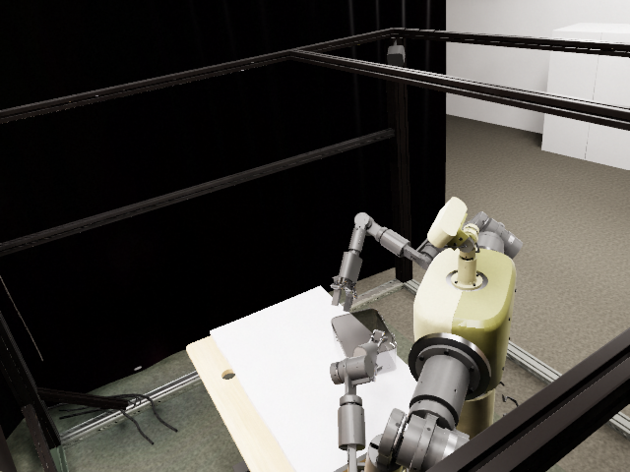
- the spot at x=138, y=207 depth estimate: 227 centimetres.
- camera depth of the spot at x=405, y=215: 311 centimetres.
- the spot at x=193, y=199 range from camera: 269 centimetres.
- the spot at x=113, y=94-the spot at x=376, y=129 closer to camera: The spot at x=113, y=94.
